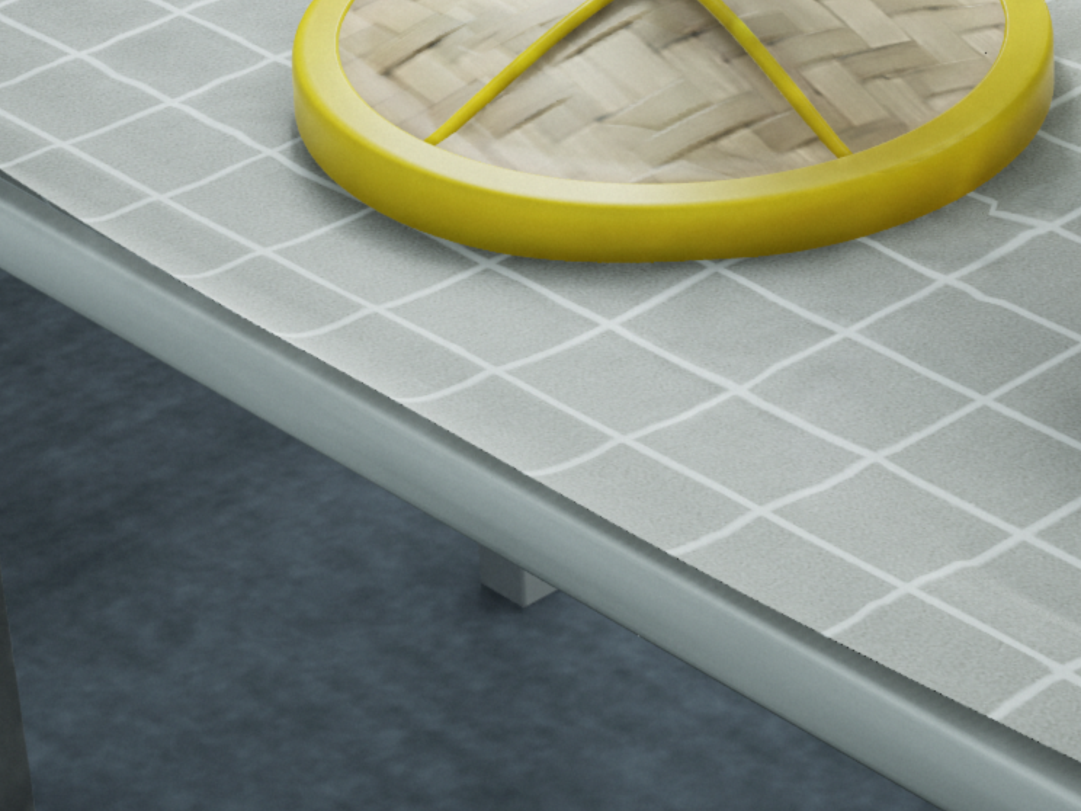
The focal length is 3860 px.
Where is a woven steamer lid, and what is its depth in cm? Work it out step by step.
Pixel: (722, 128)
Opposite edges: (292, 71), (1053, 71)
Apparent size = 1053 - 292 = 761 px
True size ≈ 21.3 cm
Distance = focal length · true size / apparent size = 3860 · 21.3 / 761 = 108.0 cm
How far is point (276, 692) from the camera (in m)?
2.159
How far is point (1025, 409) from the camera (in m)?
0.943
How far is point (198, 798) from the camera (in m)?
2.076
